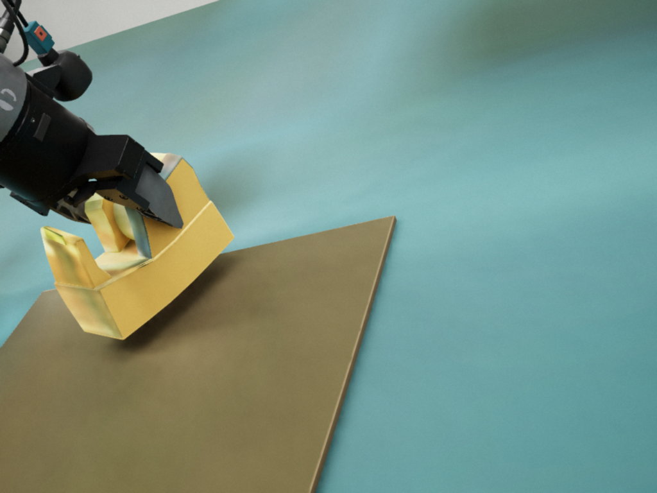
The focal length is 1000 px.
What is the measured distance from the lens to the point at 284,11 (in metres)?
1.449

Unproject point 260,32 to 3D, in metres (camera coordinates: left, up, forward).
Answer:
(0.096, 0.300, 1.399)

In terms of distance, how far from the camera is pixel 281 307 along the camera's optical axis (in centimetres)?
70.4

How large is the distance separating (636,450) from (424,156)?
415 millimetres

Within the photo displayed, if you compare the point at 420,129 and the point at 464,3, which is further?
the point at 464,3

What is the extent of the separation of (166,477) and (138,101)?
822 mm

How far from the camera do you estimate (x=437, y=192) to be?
78.3 cm

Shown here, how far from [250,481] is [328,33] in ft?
2.703

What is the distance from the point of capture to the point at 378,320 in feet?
2.151

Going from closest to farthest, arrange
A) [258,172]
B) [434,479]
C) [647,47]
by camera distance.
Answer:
[434,479], [647,47], [258,172]

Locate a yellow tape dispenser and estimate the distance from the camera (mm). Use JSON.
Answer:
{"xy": [94, 292], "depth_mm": 694}

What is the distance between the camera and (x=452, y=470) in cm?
51.1

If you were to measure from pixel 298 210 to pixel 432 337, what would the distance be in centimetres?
26.3

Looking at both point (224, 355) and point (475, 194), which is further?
point (475, 194)

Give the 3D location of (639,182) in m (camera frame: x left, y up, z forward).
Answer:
(-0.214, 0.044, 0.686)

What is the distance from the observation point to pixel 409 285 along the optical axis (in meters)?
0.679

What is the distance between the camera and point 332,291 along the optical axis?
27.49 inches

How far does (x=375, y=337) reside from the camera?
0.640m
